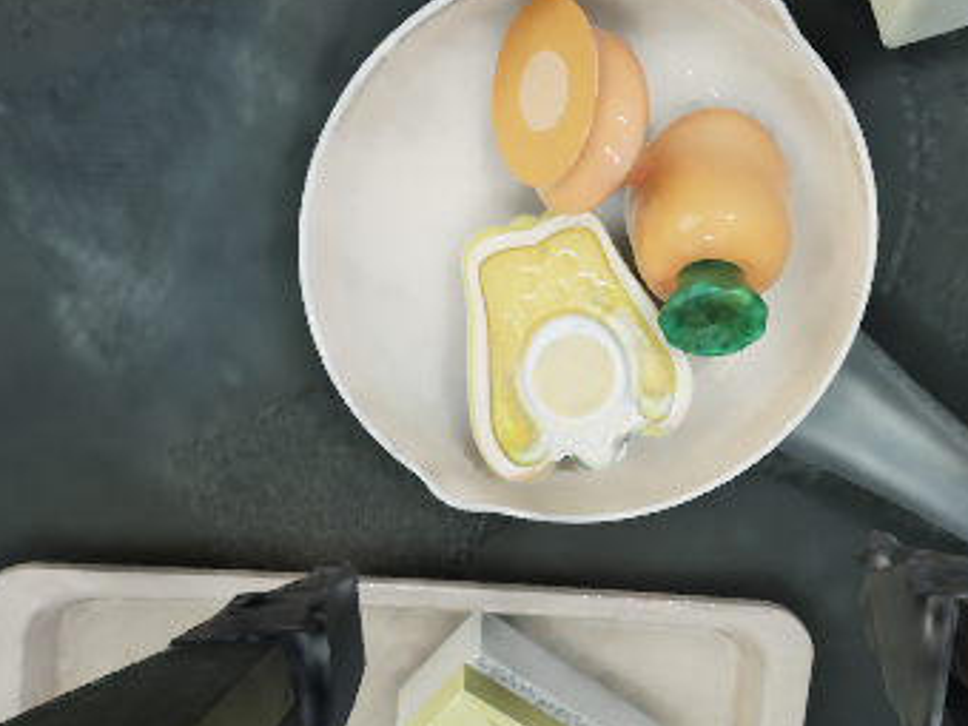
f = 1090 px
Is the orange toy vegetable near (718, 183) small enough across to fit a 7 centimetres opening? (yes/no) Answer: Yes.
how long is the orange toy vegetable near (718, 183) Answer: The length of the orange toy vegetable near (718, 183) is about 5 centimetres.
Need depth of the orange toy vegetable near (718, 183) from the camera. Answer: The distance from the camera to the orange toy vegetable near (718, 183) comes out to 22 centimetres.
